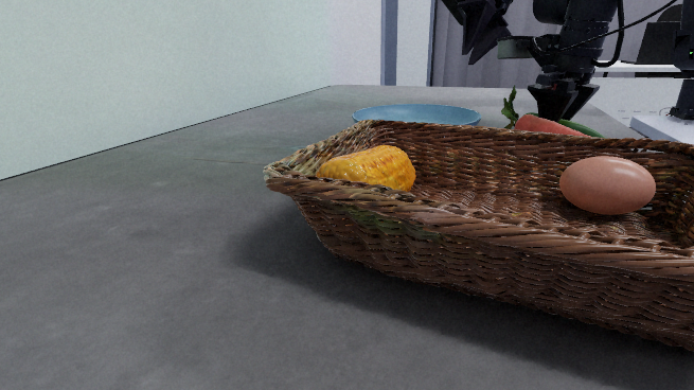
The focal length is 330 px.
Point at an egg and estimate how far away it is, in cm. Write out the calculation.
Location: (614, 176)
Edges: (604, 213), (610, 156)
Apparent size = √((610 − 604)² + (213 − 156)²) = 57 px
Actual size ≈ 4.2 cm
Distance from the camera = focal length × actual size / apparent size = 330 × 4.2 / 57 = 24.3 cm
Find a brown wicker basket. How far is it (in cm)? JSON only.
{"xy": [573, 250], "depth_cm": 13.4}
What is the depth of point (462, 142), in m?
0.324
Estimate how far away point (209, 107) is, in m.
0.686
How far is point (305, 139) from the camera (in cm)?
54.2
